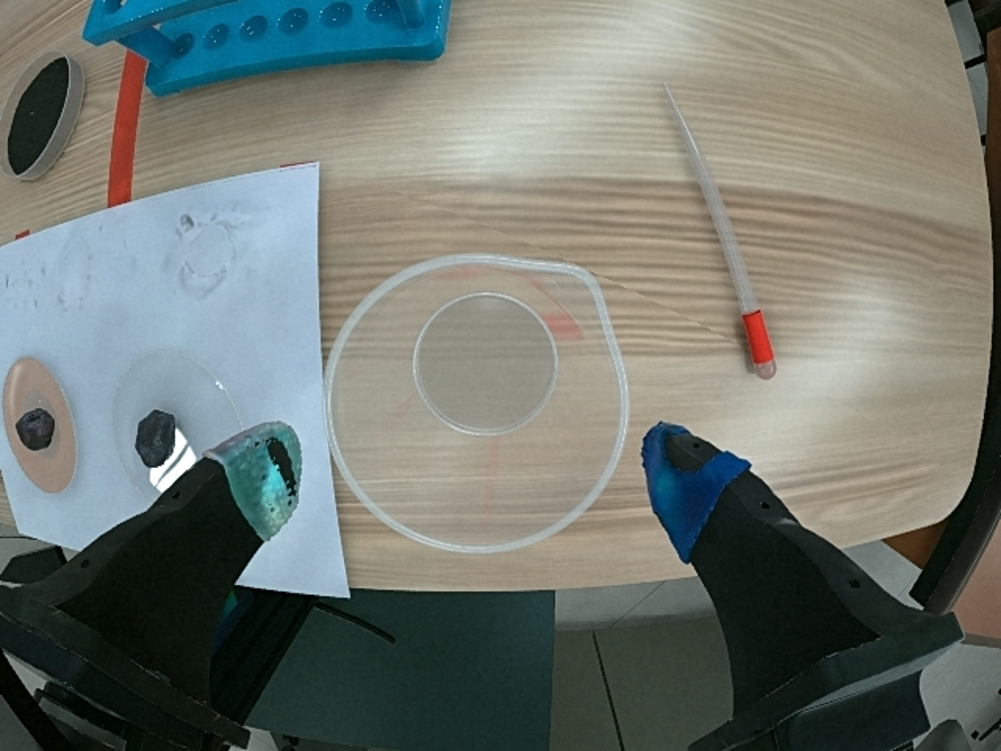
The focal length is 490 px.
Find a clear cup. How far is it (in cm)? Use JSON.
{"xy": [438, 351], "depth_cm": 20.1}
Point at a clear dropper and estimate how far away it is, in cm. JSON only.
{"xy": [759, 348], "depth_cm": 19.9}
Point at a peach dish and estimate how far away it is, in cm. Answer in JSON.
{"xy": [47, 467], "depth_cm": 21.9}
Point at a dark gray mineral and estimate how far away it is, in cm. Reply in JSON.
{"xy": [157, 432], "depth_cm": 19.3}
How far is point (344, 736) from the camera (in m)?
0.521
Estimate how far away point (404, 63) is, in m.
0.188
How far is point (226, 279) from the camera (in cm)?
20.2
